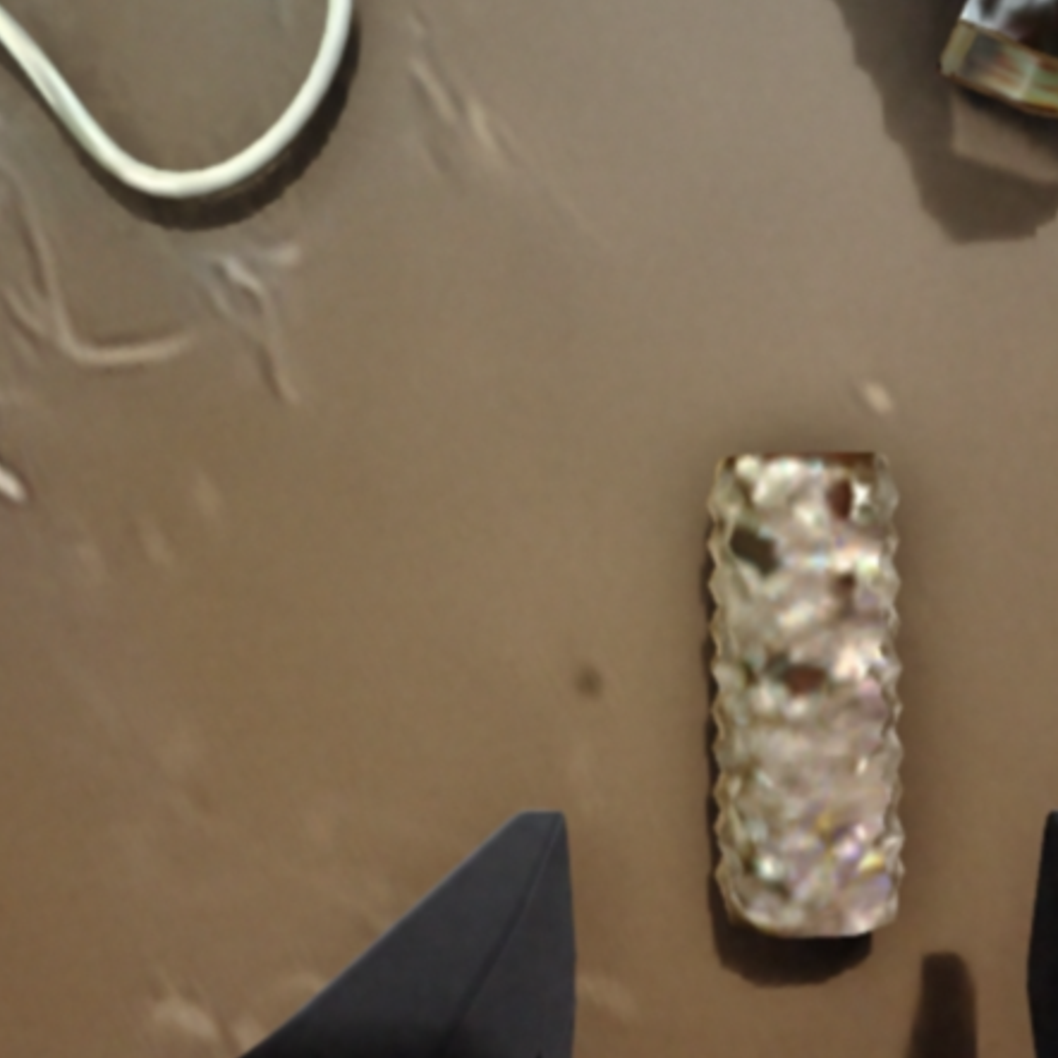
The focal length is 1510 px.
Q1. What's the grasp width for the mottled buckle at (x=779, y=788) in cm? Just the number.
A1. 1.3

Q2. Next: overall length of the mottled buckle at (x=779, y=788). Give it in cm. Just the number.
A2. 3.4

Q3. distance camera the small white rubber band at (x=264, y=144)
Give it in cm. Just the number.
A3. 11.5

